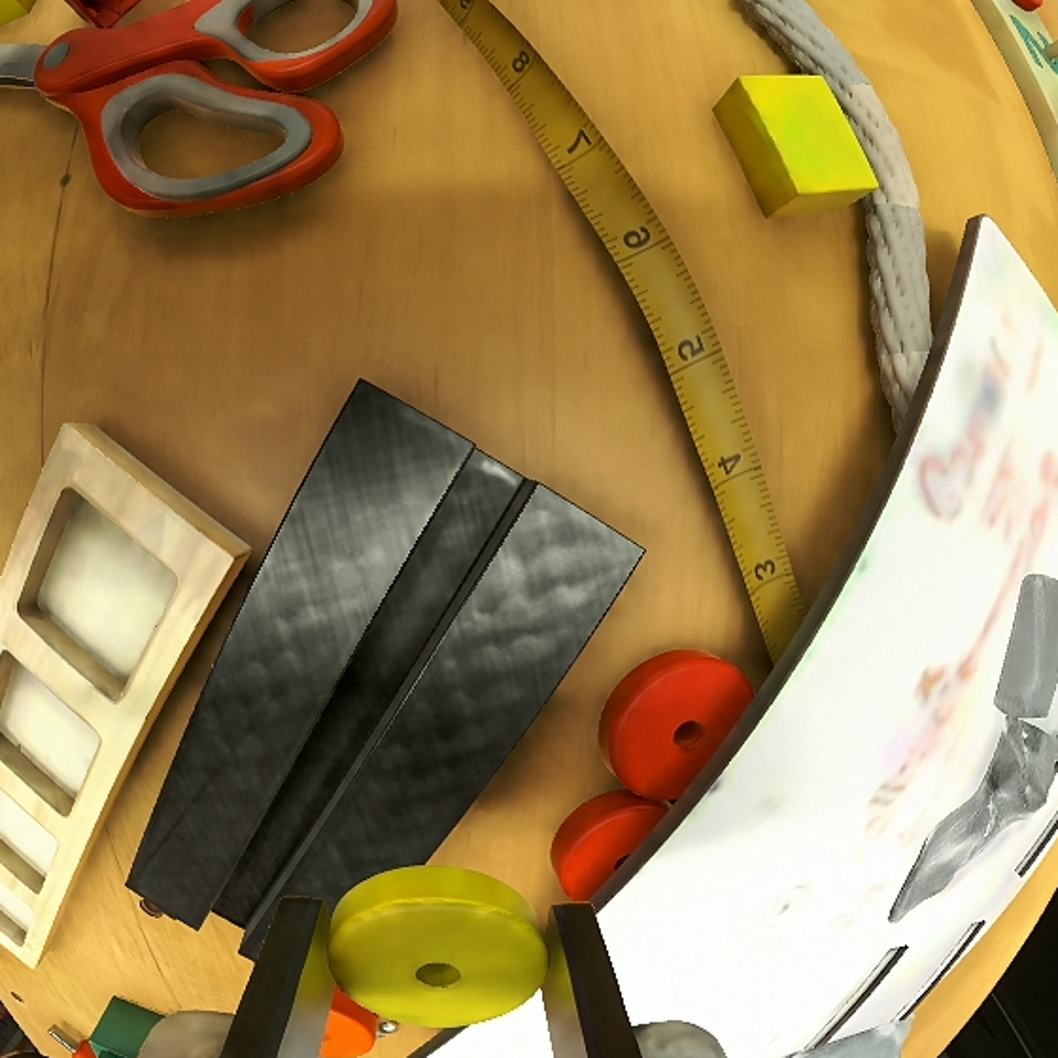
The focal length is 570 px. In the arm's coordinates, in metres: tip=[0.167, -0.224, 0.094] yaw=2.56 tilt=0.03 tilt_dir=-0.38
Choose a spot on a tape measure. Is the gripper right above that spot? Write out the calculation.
Tape measure: at (694, 329)
Where the gripper would land: (444, 824)
Offset right in the image ≈ 0.050 m
Offset up in the image ≈ 0.106 m
Image right, in the arm's axes = (cos(yaw), sin(yaw)) = (cos(2.56), sin(2.56)) = (-0.836, 0.549)
Image up, in the arm's axes = (-sin(yaw), cos(yaw)) = (-0.549, -0.836)
Move = offset right · image right + offset up · image up = 0.050 · (-0.836, 0.549) + 0.106 · (-0.549, -0.836) = (-0.100, -0.061) m
New position = tip + move = (0.167, -0.224) + (-0.100, -0.061) = (0.067, -0.285) m
Distance to move = √((-0.100)² + (-0.061)²) = 0.117 m
Lined up (within 0.02 m)? 0.117 ≥ 0.02, so no
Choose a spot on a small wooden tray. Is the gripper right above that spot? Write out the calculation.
Small wooden tray: at (36, 688)
Where the gripper would land: (444, 824)
Offset right in the image ≈ -0.114 m
Offset up in the image ≈ 0.020 m
Image right, in the arm's axes = (cos(yaw), sin(yaw)) = (cos(2.56), sin(2.56)) = (-0.836, 0.549)
Image up, in the arm's axes = (-sin(yaw), cos(yaw)) = (-0.549, -0.836)
Move = offset right · image right + offset up · image up = -0.114 · (-0.836, 0.549) + 0.020 · (-0.549, -0.836) = (0.084, -0.079) m
New position = tip + move = (0.167, -0.224) + (0.084, -0.079) = (0.251, -0.303) m
Distance to move = √(0.084² + (-0.079)²) = 0.115 m
Lined up (within 0.02 m)? 0.115 ≥ 0.02, so no
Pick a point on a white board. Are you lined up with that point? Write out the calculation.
White board: at (879, 832)
Where the gripper would land: (444, 824)
Offset right in the image ≈ 0.114 m
Offset up in the image ≈ -0.011 m
Image right, in the arm's axes = (cos(yaw), sin(yaw)) = (cos(2.56), sin(2.56)) = (-0.836, 0.549)
Image up, in the arm's axes = (-sin(yaw), cos(yaw)) = (-0.549, -0.836)
Move = offset right · image right + offset up · image up = 0.114 · (-0.836, 0.549) + (-0.011) · (-0.549, -0.836) = (-0.089, 0.072) m
New position = tip + move = (0.167, -0.224) + (-0.089, 0.072) = (0.078, -0.152) m
Distance to move = √((-0.089)² + 0.072²) = 0.114 m
Lined up (within 0.02 m)? 0.114 ≥ 0.02, so no
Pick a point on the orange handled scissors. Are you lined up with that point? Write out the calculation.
Orange handled scissors: at (112, 89)
Where the gripper would land: (444, 824)
Offset right in the image ≈ -0.086 m
Offset up in the image ≈ 0.179 m
Image right, in the arm's axes = (cos(yaw), sin(yaw)) = (cos(2.56), sin(2.56)) = (-0.836, 0.549)
Image up, in the arm's axes = (-sin(yaw), cos(yaw)) = (-0.549, -0.836)
Move = offset right · image right + offset up · image up = -0.086 · (-0.836, 0.549) + 0.179 · (-0.549, -0.836) = (-0.026, -0.197) m
New position = tip + move = (0.167, -0.224) + (-0.026, -0.197) = (0.141, -0.421) m
Distance to move = √((-0.026)² + (-0.197)²) = 0.199 m
Lined up (within 0.02 m)? 0.199 ≥ 0.02, so no
